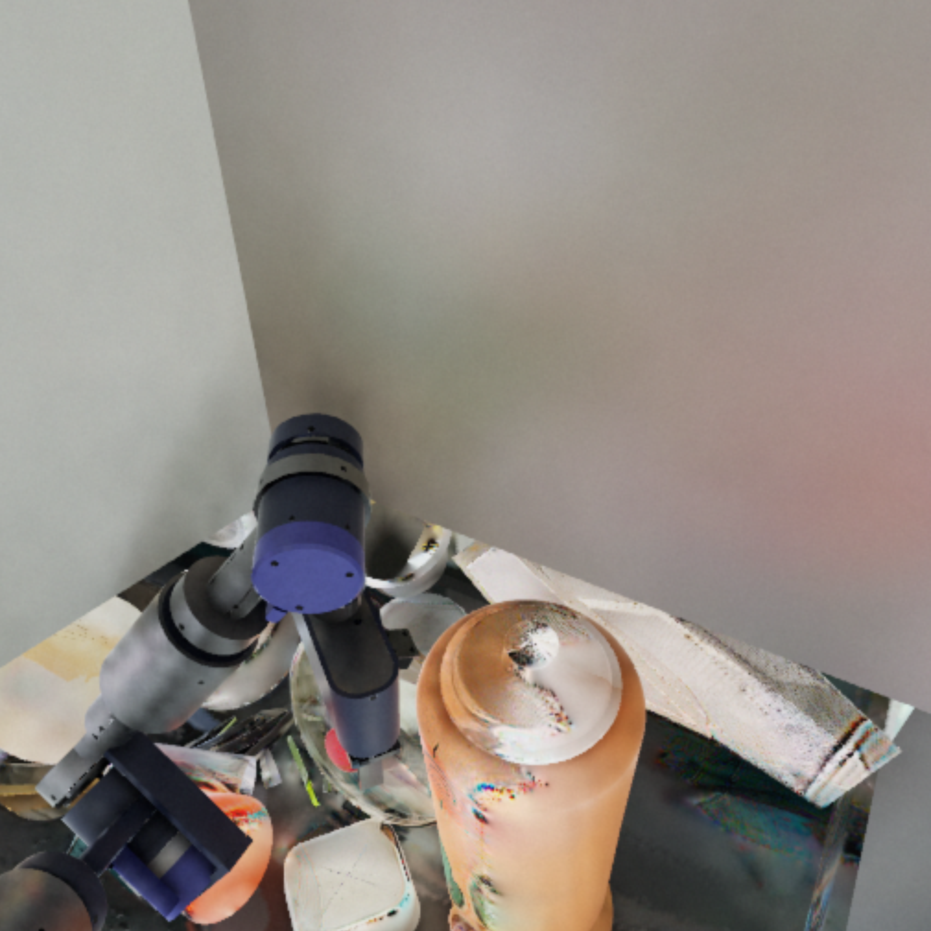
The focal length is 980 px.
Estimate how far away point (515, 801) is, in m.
0.738
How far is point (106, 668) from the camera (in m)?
0.657
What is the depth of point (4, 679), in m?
1.352
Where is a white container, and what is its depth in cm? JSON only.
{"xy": [343, 917], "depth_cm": 105.2}
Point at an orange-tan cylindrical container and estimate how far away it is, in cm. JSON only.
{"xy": [537, 856], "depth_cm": 80.2}
